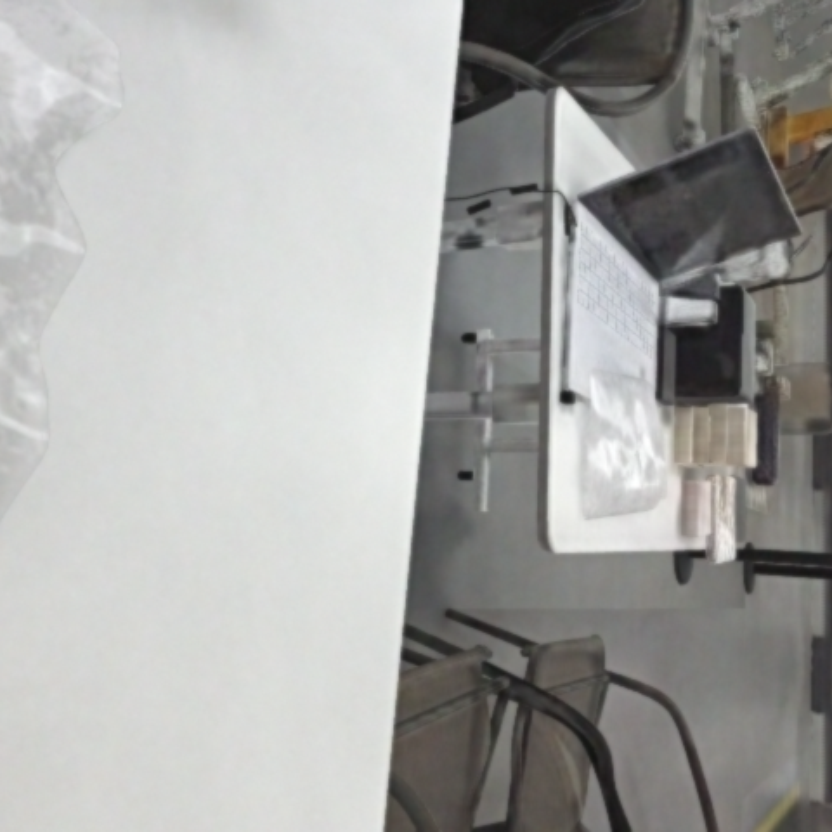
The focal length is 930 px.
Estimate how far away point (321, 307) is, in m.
0.549
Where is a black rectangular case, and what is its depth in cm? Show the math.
Pixel: (663, 352)
Edge pixels: (664, 405), (667, 327)
Size in pixels = sqrt((667 - 664)^2 + (405 - 327)^2) = 78 px
Physical size ≈ 12.8 cm
Distance = focal length * physical size / size in pixels = 930 * 12.8 / 78 = 152.6 cm
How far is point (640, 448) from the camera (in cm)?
136.2
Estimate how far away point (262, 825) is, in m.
0.494
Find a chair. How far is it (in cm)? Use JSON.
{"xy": [430, 754], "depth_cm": 143.1}
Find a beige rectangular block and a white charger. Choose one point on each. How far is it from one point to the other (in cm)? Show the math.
Beige rectangular block: pixel (701, 455), depth ≈ 161.0 cm
White charger: pixel (704, 309), depth ≈ 148.9 cm
Offset in the image plane ≈ 24.1 cm
Depth offset = 161.0 - 148.9 = 12.1 cm
Total distance = sqrt(offset in the image plane^2 + depth offset^2) = sqrt(24.1^2 + 12.1^2) = 27.0 cm
